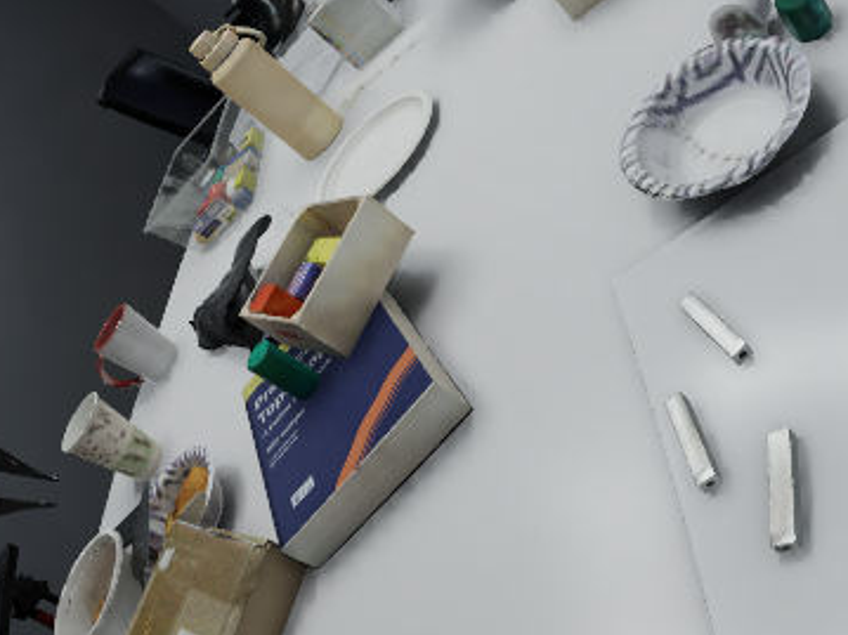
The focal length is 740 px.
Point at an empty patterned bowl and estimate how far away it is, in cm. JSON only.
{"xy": [726, 116], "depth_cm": 52.1}
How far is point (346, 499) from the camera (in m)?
0.533
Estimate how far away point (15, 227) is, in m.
2.287
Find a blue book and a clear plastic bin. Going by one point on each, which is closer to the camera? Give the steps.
Blue book: at (360, 404), depth ≈ 56.9 cm
Clear plastic bin: at (211, 187), depth ≈ 120.3 cm
Depths: 56.9 < 120.3
Answer: blue book
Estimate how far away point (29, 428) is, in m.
1.962
